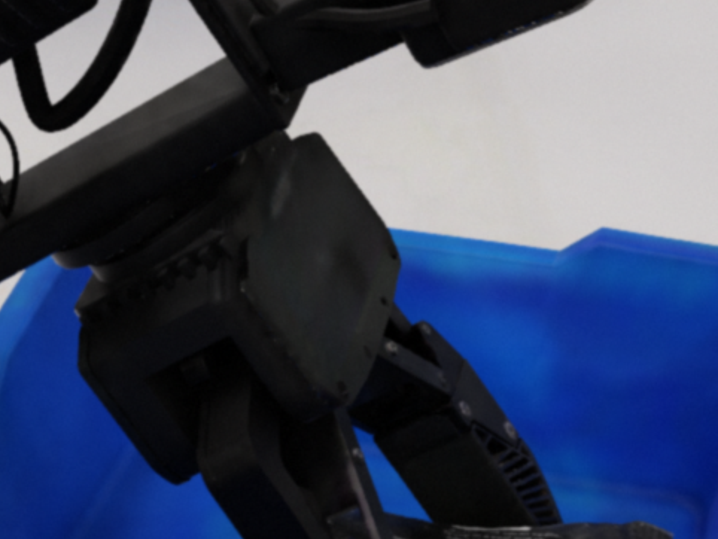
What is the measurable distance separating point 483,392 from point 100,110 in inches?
13.91

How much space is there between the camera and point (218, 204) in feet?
1.822

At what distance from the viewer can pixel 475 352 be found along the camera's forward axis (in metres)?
0.745

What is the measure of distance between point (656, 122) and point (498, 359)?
0.873ft

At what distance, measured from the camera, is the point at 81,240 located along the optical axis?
56.0 cm

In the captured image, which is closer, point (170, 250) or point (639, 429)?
point (170, 250)

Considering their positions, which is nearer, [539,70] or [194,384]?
[194,384]

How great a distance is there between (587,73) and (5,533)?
44.1cm

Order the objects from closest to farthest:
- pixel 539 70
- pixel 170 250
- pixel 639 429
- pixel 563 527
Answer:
pixel 170 250, pixel 563 527, pixel 639 429, pixel 539 70

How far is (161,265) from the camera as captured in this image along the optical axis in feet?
1.817

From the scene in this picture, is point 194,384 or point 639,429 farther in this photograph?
point 639,429

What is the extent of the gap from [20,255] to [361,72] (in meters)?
0.459

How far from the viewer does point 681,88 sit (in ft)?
3.321

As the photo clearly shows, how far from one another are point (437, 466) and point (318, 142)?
101 mm

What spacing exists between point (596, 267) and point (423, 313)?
0.056 m

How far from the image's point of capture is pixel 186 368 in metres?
0.563

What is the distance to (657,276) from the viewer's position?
72.9cm

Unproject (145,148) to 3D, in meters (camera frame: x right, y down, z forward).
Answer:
(-0.049, -0.028, 0.546)

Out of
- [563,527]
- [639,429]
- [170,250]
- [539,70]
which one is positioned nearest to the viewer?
[170,250]

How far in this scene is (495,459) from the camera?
64.4 cm

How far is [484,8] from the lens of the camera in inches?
19.87

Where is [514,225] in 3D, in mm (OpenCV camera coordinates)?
(58, -16, 902)

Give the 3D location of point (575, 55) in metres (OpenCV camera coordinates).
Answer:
(0.093, -0.092, 1.034)
